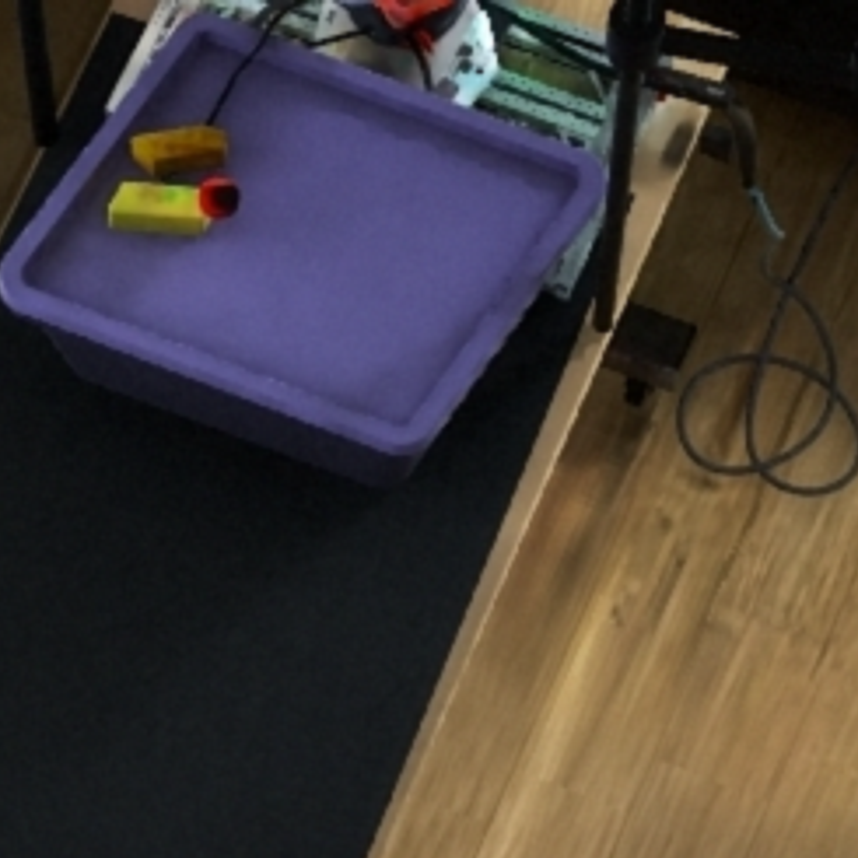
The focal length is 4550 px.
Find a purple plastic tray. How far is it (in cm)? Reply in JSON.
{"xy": [411, 239], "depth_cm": 429.1}
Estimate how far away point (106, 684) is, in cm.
434.2
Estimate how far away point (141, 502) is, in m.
4.412
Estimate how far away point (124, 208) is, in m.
4.284
